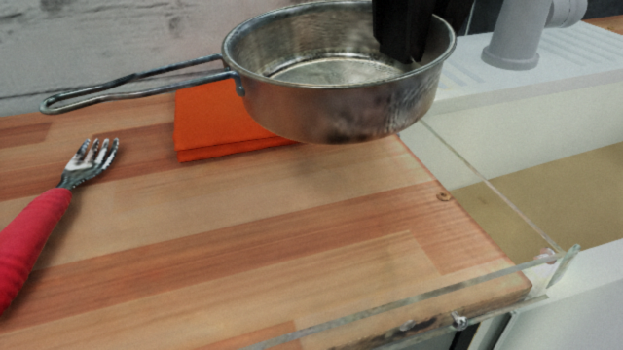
> distance from camera to the silver pan at (x=293, y=66)? Round it. Spell it out.
Twenty centimetres.
> Find the depth of the spot at pixel (x=119, y=80). Round it. Spell it out.
Fourteen centimetres.
> Which is more close to camera, the tap lever at (x=577, y=9) or the fork at (x=23, y=241)?
The fork.
> What's the depth to the spot at pixel (x=319, y=186)? Round it. Spell it out.
Twenty-two centimetres.
> So how far away from us is the spot at pixel (x=153, y=294) in this picture? Round it. Spell it out.
Sixteen centimetres.
> how far away is the spot at pixel (x=451, y=17) from the camera in this shot
Round it. Spell it out.
Seventeen centimetres.
> distance from camera to the spot at pixel (x=300, y=249)? Round it. Spell it out.
Eighteen centimetres.
